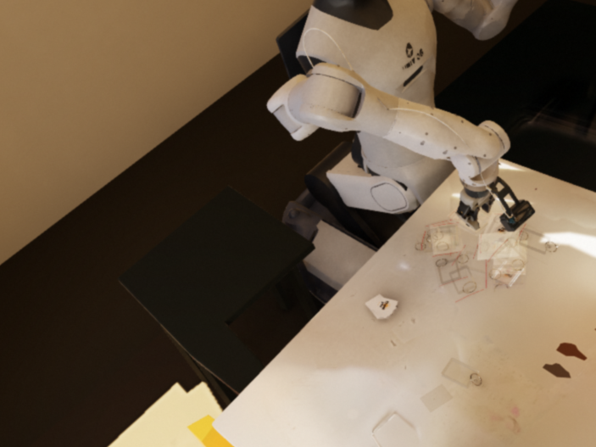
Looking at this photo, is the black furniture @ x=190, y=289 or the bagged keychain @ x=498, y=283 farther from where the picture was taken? black furniture
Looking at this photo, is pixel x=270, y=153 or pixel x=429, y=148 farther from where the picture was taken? pixel x=270, y=153
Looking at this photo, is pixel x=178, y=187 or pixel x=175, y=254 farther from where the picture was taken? pixel x=178, y=187
